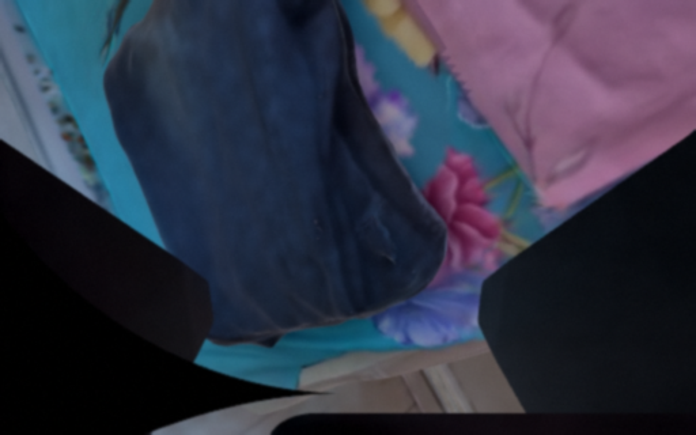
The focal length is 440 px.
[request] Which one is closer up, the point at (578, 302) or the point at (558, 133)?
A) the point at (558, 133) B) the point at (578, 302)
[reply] B)
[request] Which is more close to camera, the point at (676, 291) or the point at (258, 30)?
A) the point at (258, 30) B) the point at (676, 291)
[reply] B)
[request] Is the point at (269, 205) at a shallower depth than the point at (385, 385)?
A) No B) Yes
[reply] B)
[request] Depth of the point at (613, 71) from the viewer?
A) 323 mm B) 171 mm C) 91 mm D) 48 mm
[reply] B)
